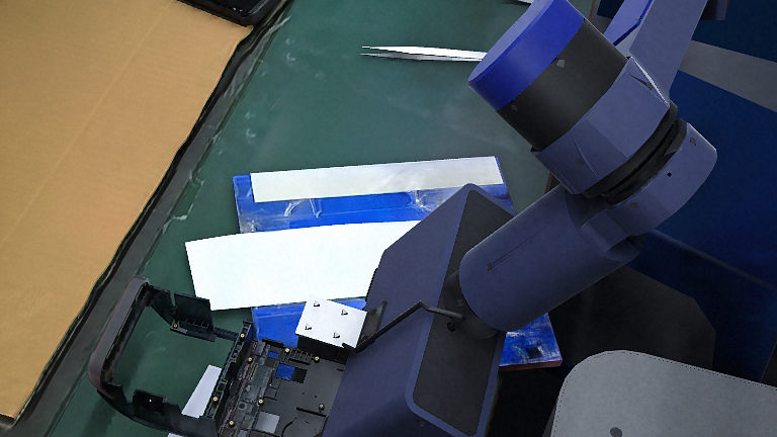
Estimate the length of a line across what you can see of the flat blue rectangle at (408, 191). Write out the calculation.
True size ≈ 20.6 cm
Opposite edges: (235, 204), (505, 184)
Size in the image = √((505 - 235)² + (204 - 184)²) = 271 px
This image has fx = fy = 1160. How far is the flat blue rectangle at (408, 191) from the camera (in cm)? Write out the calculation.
Distance = focal length × true size / size in the image = 1160 × 20.6 / 271 = 88.2 cm
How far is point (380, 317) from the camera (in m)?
0.62
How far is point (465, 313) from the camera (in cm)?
57.1
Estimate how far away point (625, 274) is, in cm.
171.1
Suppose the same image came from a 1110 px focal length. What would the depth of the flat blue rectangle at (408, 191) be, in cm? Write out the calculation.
Distance = focal length × true size / size in the image = 1110 × 20.6 / 271 = 84.4 cm
